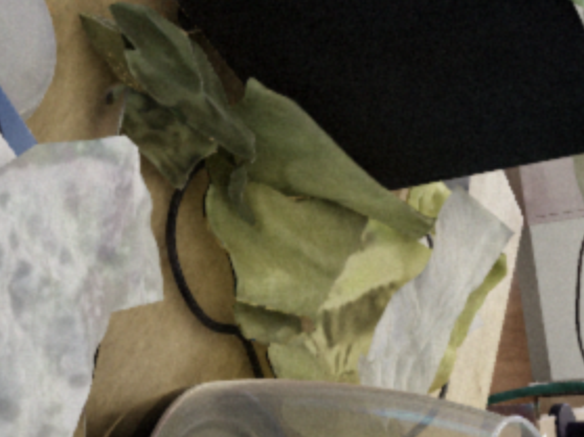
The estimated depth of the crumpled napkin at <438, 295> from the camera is 64.2 centimetres.
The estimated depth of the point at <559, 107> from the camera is 60.1 centimetres.
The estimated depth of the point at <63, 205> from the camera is 28.8 centimetres.
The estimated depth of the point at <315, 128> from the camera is 58.7 centimetres.
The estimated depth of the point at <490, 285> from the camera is 76.1 centimetres.
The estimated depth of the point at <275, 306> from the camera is 57.9 centimetres.
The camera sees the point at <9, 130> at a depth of 35.4 centimetres.
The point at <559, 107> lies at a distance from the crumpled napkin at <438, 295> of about 13.0 centimetres.
